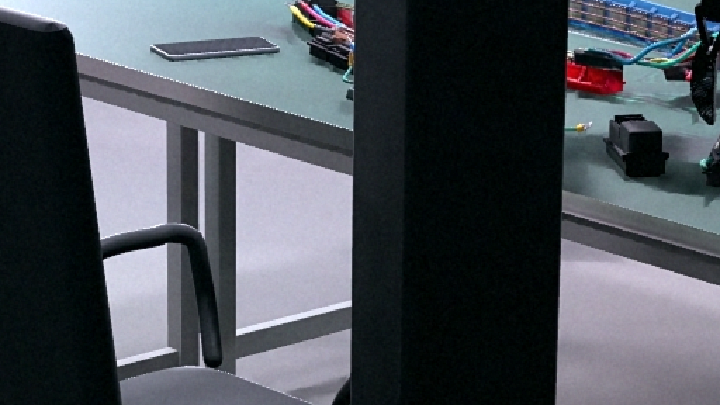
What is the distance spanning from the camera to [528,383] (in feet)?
9.237

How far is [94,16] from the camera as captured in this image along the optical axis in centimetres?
393.3

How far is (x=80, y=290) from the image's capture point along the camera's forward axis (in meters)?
2.792

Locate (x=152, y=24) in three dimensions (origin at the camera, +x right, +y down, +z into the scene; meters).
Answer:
(-0.274, -0.235, 3.887)

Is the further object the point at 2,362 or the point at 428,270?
the point at 2,362

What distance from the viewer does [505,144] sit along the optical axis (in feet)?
8.989

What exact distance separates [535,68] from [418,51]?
121 millimetres

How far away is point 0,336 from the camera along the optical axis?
2914 mm

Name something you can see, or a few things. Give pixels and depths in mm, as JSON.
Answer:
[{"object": "rail", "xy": [338, 55], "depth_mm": 3625}]

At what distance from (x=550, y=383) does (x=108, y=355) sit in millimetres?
426

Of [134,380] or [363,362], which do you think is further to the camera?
[134,380]

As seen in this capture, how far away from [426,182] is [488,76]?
11.3cm

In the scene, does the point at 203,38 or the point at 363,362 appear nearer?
the point at 363,362

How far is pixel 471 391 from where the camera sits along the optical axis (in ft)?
9.165

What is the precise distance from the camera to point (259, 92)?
3.522m

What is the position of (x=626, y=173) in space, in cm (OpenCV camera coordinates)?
(28.7, -3.1, 315.2)

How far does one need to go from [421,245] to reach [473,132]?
0.379ft

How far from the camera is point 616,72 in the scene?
139.28 inches
